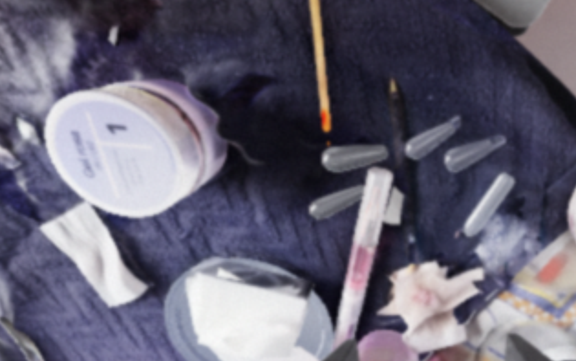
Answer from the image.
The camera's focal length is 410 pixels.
| line length the surface at x=88, y=77 to the surface at x=68, y=259 | 0.11 m |
| the pink cuticle oil pen at x=344, y=332 depth | 0.24 m |
| farther from camera (the surface at x=88, y=77 vs the surface at x=61, y=147) | the surface at x=88, y=77 |
| lens-to-surface at x=342, y=255 distance | 0.24 m |
